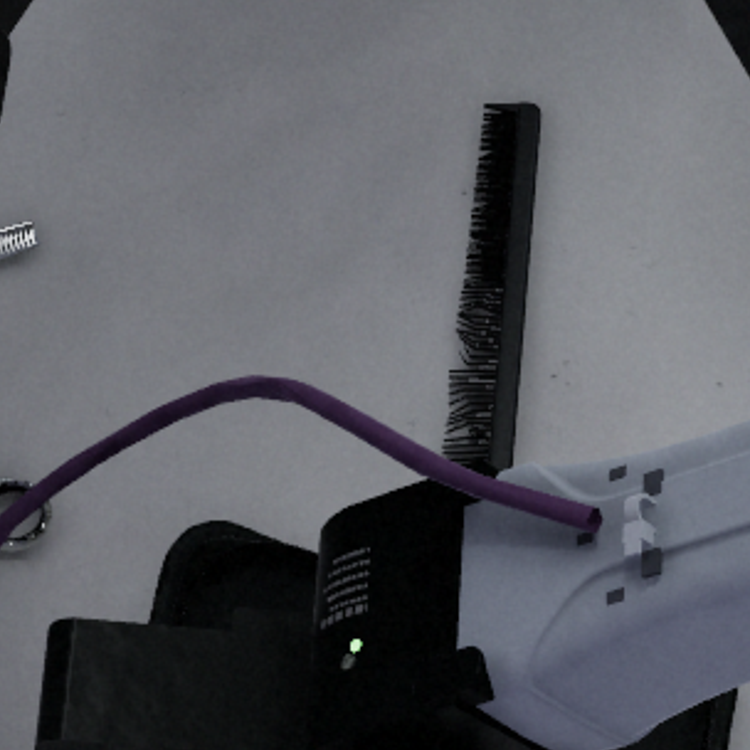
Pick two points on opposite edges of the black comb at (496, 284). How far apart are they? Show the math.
True size ~ 2.4 cm
Edges: (463, 281), (527, 287)
Apparent size = sqrt((527 - 463)**2 + (287 - 281)**2) = 64 px
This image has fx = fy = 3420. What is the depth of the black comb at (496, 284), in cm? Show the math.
Distance = focal length * true size / apparent size = 3420 * 2.4 / 64 = 128.2 cm
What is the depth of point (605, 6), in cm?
129.6
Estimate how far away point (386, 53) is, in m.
1.288
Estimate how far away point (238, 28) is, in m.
1.295
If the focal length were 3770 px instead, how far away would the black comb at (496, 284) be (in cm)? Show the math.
Distance = focal length * true size / apparent size = 3770 * 2.4 / 64 = 141.4 cm
